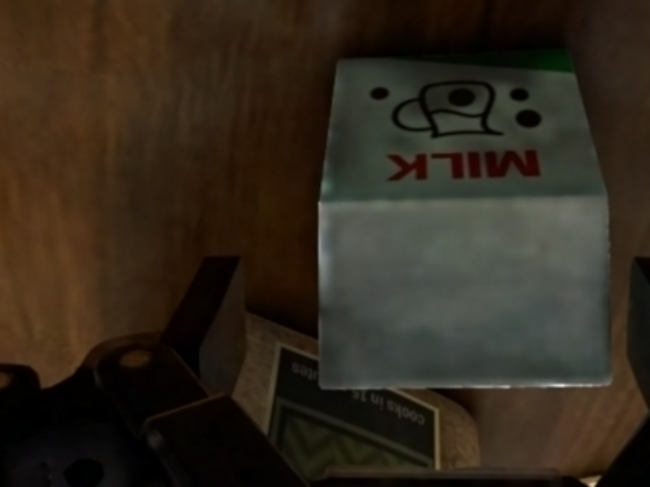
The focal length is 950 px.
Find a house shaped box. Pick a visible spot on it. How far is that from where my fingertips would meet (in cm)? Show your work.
Where the fingertips would meet: at (435, 285), depth ≈ 19.1 cm
House shaped box: at (460, 186), depth ≈ 17.2 cm
Ahead = object depth - fingertip depth = 17.2 - 19.1 = -1.9 cm
Right of the fingertips ≈ 0.4 cm
Down from the fingertips ≈ -2.0 cm
Straight-line distance = √(ahead² + right² + down²) = √((-1.9)² + 0.4² + (-2.0)²) = 2.8 cm
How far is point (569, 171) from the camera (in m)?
0.17
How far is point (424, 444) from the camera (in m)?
0.26
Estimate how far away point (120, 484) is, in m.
0.14
